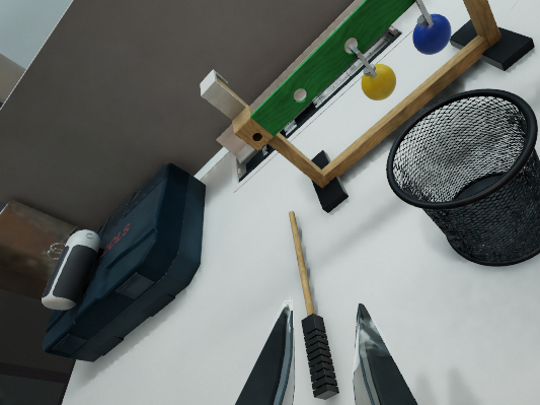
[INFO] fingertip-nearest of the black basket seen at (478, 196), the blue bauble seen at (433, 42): The black basket
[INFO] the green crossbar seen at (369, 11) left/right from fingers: 4.4 cm to the right
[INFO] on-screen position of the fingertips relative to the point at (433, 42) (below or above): Below
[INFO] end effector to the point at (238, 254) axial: 26.9 cm
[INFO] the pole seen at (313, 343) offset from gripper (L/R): 0.3 cm to the left
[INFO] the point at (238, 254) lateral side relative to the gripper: Left
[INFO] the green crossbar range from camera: 27.4 cm
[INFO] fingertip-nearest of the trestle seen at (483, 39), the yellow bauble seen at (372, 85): The yellow bauble
